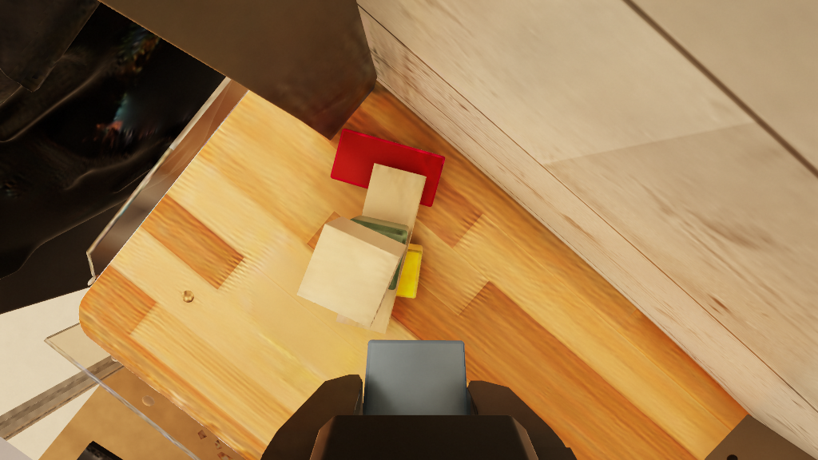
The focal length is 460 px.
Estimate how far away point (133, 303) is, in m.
0.295
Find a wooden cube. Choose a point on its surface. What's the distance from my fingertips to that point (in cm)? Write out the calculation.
Where the fingertips would meet: pixel (415, 409), depth ≈ 13.1 cm
Wooden cube: pixel (341, 283), depth ≈ 16.5 cm
Forward = object depth - fingertip depth = 16.5 - 13.1 = 3.4 cm
Right of the fingertips ≈ -2.6 cm
Down from the fingertips ≈ -3.2 cm
Distance = √(forward² + right² + down²) = √(3.4² + (-2.6)² + (-3.2)²) = 5.3 cm
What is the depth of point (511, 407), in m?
0.112
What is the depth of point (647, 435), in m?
0.301
